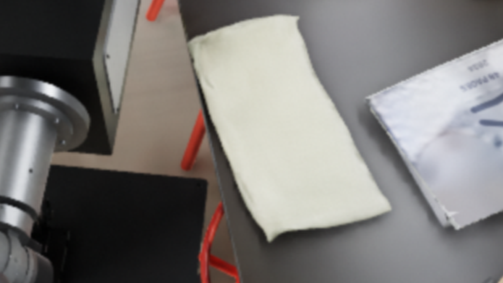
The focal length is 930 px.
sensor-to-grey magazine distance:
1.34 metres
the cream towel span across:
0.18 metres
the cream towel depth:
1.34 metres
